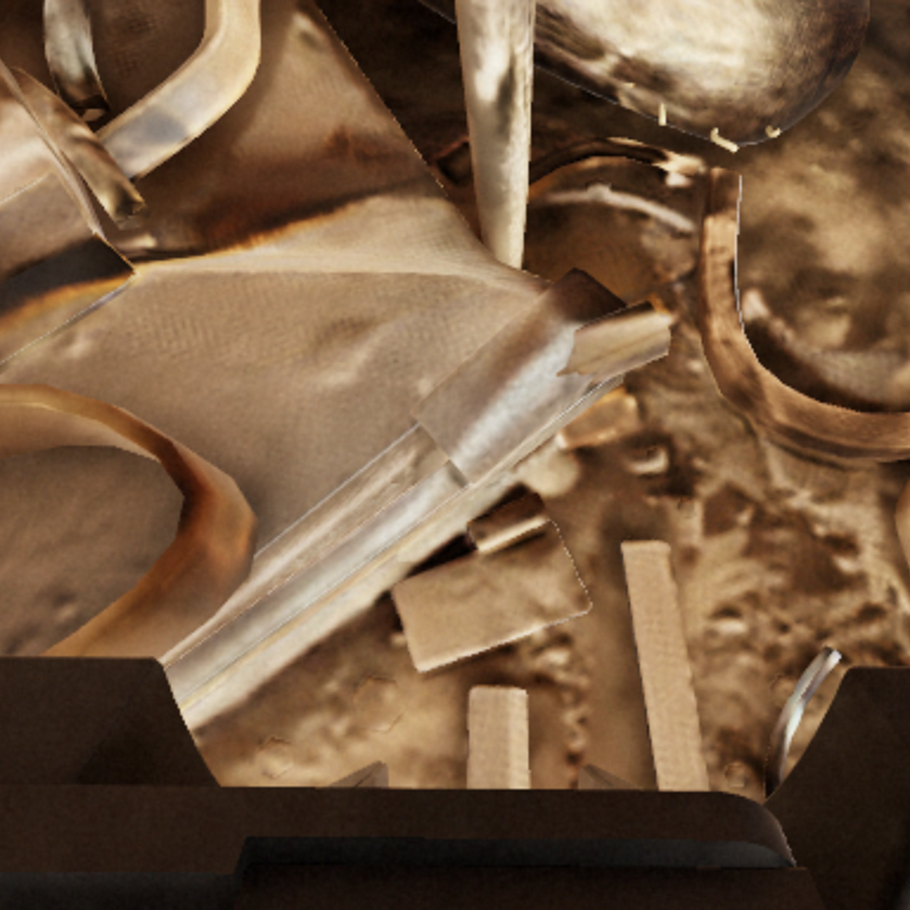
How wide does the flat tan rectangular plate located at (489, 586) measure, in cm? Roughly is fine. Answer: Just about 3cm.
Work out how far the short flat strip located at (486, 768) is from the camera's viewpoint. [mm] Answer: Roughly 191mm.
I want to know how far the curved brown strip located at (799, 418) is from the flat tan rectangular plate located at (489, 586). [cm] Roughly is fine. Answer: Around 10cm, point to point.
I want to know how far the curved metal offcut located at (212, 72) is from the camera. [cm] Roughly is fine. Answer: Approximately 17cm.
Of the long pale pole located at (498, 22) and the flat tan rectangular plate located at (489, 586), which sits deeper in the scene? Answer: The farther one is the flat tan rectangular plate.
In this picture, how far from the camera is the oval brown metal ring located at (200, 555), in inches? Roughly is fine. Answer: About 5in.
